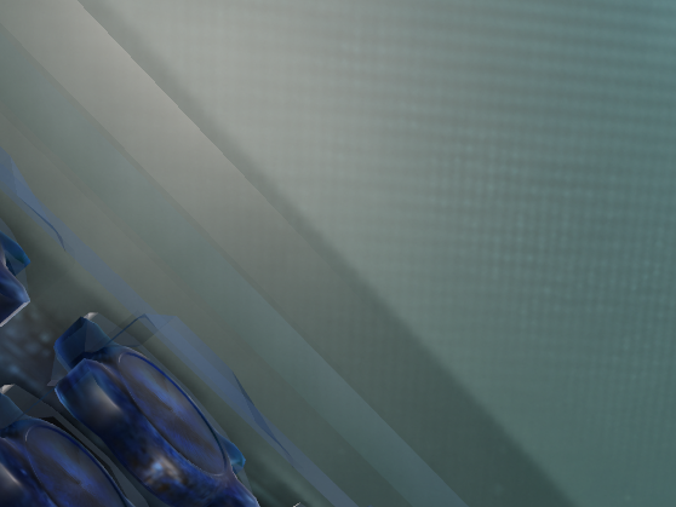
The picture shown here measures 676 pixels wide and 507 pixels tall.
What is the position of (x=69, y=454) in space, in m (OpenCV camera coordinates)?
(-0.050, 0.037, 0.231)

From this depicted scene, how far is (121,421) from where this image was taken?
20.7cm

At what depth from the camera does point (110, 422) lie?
0.681 ft

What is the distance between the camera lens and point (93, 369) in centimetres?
20.6

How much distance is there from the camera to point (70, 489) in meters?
0.22

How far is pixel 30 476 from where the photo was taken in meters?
0.21

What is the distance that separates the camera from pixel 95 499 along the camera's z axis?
226 mm

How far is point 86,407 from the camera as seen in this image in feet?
0.68

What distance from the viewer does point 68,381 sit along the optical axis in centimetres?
20.6

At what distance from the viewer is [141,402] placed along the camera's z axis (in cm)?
21.3
